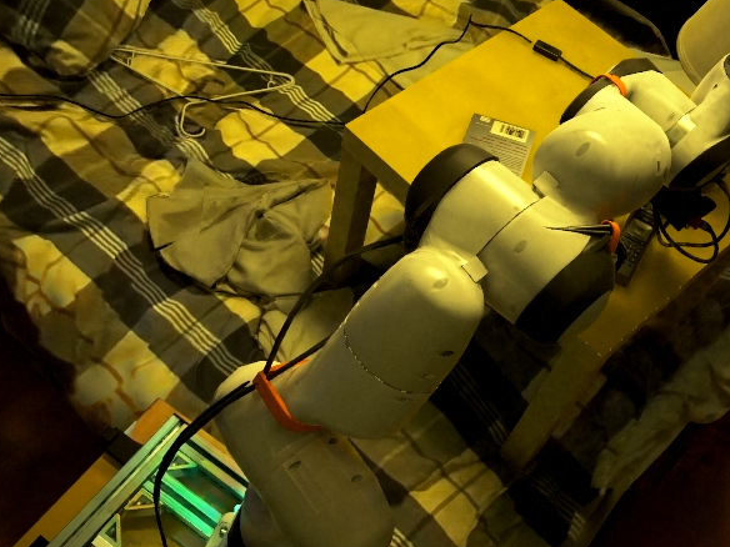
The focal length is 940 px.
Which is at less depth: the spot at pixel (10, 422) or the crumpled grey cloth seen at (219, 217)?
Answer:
crumpled grey cloth seen at (219, 217)
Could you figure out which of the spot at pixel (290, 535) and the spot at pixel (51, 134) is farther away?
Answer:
spot at pixel (51, 134)
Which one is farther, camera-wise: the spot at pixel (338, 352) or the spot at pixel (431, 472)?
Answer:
spot at pixel (431, 472)
